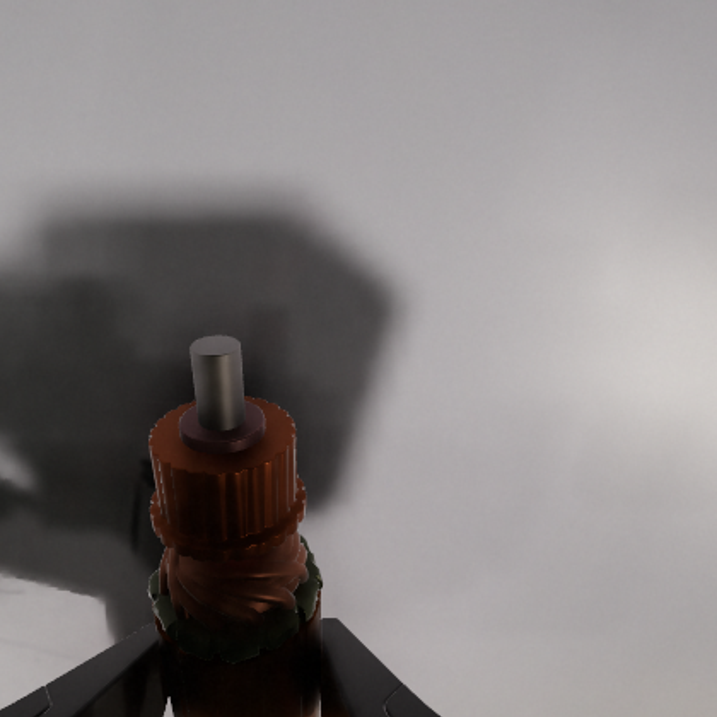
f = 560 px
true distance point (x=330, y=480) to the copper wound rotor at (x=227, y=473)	1.6 inches
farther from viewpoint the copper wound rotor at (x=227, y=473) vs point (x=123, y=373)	point (x=123, y=373)
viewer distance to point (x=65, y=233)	3.5 inches
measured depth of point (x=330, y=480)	4.6 inches
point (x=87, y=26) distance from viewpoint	3.1 inches
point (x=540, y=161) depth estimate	3.7 inches
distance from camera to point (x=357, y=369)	4.2 inches
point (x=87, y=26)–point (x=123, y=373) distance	2.1 inches
